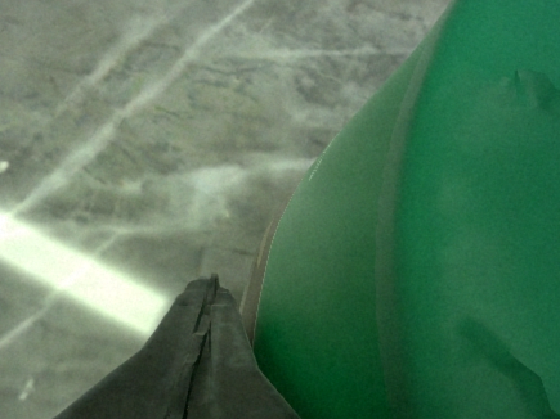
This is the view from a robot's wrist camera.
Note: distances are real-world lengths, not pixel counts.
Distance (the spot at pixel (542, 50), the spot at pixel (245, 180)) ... 11.1 cm.
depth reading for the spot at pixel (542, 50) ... 7.1 cm.
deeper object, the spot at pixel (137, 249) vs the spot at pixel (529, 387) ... The spot at pixel (137, 249).
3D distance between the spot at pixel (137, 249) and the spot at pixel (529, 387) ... 11.8 cm.
